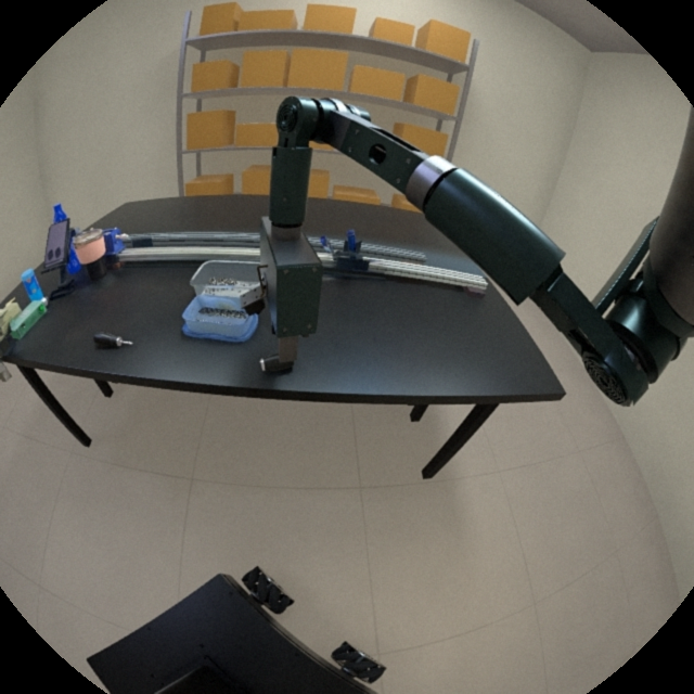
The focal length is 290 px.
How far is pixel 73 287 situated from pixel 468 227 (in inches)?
34.79

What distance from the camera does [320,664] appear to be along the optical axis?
0.383m

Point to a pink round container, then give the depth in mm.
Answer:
(85, 251), 474 mm

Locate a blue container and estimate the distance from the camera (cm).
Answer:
(233, 331), 46.7 cm

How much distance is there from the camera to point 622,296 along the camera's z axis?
0.141 meters

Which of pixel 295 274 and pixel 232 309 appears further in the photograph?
pixel 232 309

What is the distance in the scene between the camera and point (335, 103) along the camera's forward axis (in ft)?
0.689

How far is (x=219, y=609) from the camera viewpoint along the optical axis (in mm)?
439

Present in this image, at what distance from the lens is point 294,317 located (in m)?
0.287

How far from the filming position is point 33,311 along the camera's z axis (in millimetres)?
397

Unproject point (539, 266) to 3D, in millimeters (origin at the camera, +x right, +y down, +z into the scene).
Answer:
(119, -50, 147)

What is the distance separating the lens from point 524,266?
15.3 cm

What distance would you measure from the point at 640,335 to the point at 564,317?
0.189 ft

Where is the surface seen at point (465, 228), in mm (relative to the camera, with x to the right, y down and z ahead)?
(79, -79, 172)

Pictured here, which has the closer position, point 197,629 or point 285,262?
point 285,262

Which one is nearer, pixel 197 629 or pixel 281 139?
pixel 281 139

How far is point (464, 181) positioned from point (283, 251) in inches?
7.01

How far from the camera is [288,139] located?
0.220 metres

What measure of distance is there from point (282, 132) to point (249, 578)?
0.950 meters
